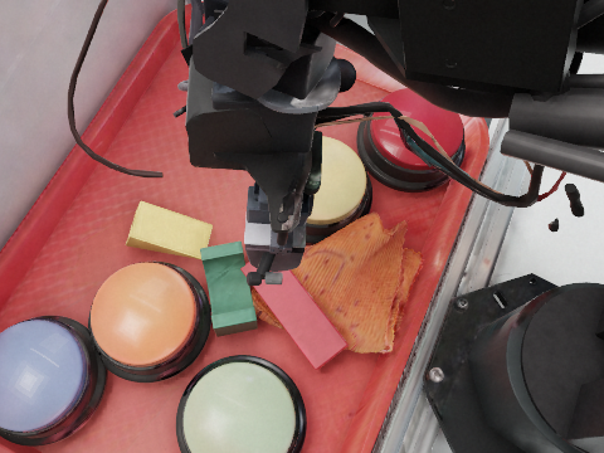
By how much does the camera's distance to the green arch block located at <224, 305> exceed its distance to the blue button located at <45, 402> (cm)? Digits only. -> 5.5
By how much does the camera's distance to the surface at <98, 254> exceed its distance to the orange button located at <145, 335> (cm)? Digits only. -> 6.0
The orange cloth located at <350, 261> is how far from the camera (cm)? Digits only. -> 42.0
Need depth of the surface at <302, 347> from the camera. I need it in cm. Digits only. -> 40.2
How far does the red block located at <308, 340> lie from the point of view of this shot (cm)? Digits only. -> 40.3
